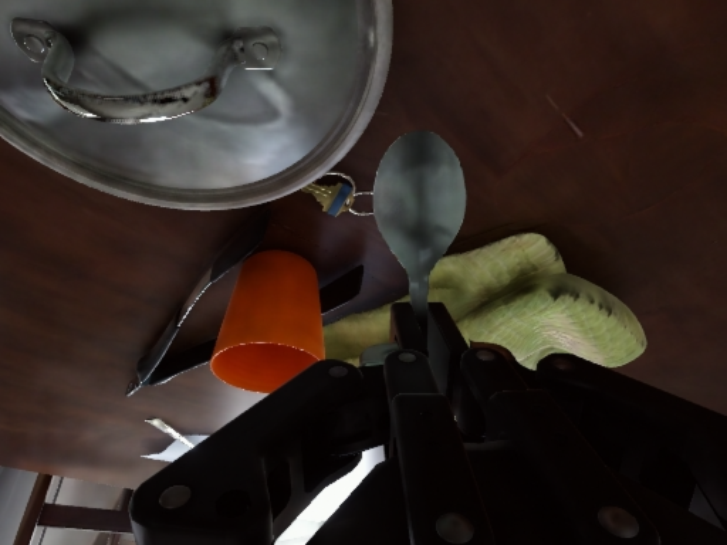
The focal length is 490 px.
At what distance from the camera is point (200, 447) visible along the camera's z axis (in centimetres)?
9.4

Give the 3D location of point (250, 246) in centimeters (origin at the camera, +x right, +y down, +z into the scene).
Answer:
(-7.3, -1.7, 31.6)

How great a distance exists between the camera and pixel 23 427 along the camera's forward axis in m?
0.641

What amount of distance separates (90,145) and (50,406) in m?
0.478

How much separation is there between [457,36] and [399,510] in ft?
0.723

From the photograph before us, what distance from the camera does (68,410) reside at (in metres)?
0.597

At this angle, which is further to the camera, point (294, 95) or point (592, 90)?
point (592, 90)

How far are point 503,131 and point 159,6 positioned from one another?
184 mm

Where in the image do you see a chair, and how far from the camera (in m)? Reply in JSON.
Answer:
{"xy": [94, 518], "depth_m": 0.954}

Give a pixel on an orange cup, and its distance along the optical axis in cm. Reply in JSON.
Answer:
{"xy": [283, 320], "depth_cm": 31.2}

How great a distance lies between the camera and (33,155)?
239 millimetres

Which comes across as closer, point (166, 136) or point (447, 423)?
point (447, 423)

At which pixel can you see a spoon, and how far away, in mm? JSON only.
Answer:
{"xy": [408, 205], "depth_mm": 163}

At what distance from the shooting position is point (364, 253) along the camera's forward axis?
0.365m

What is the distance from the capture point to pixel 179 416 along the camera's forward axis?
2.024 ft

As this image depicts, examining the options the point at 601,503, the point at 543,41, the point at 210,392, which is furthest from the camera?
the point at 210,392

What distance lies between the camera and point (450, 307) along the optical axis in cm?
37.8

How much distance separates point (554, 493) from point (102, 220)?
0.336 meters

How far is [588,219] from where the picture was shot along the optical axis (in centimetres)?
33.9

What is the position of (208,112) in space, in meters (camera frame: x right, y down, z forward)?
(-0.070, -0.072, 0.221)
